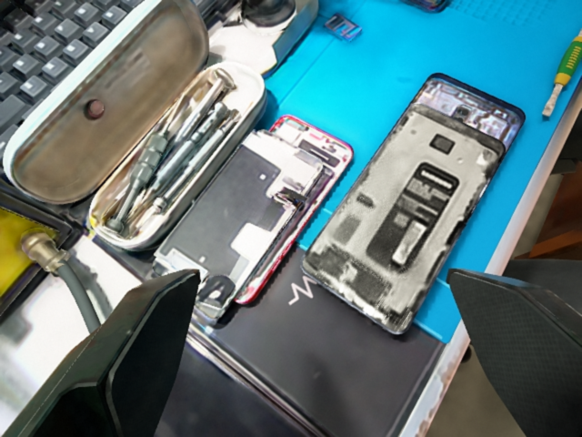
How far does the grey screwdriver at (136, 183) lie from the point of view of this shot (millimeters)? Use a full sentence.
The grey screwdriver at (136, 183) is at a depth of 216 mm.

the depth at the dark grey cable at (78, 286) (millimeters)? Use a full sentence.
The range from the camera to the dark grey cable at (78, 286) is 194 mm.

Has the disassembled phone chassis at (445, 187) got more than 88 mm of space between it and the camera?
yes

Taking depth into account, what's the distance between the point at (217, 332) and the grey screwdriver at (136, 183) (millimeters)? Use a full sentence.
A straight line from the point at (217, 332) to the grey screwdriver at (136, 183) would be 114 mm long.

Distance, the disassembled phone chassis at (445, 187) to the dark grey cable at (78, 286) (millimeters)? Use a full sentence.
distance from the disassembled phone chassis at (445, 187) to the dark grey cable at (78, 286) is roughly 244 mm

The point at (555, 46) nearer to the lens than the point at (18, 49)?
no

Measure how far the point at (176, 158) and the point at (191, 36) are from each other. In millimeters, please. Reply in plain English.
Straight-line distance, the point at (176, 158) to the point at (191, 36): 94 mm.

